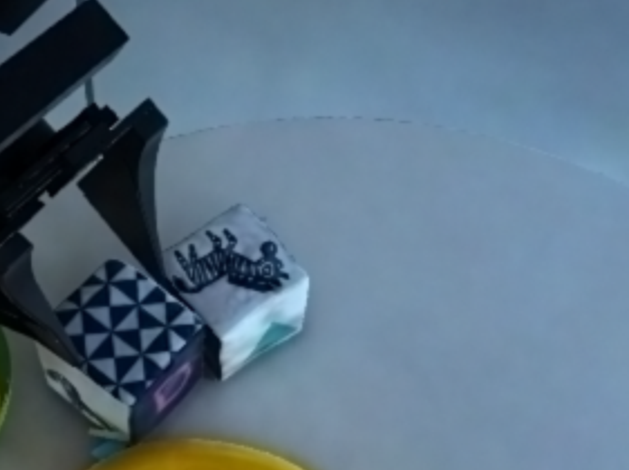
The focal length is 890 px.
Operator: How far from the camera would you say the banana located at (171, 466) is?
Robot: ~55.2 cm
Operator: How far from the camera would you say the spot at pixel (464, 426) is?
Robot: ~64.4 cm
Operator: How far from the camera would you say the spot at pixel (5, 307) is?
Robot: ~47.5 cm
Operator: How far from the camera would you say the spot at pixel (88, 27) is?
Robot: ~40.7 cm
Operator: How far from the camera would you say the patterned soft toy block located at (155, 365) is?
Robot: ~53.9 cm
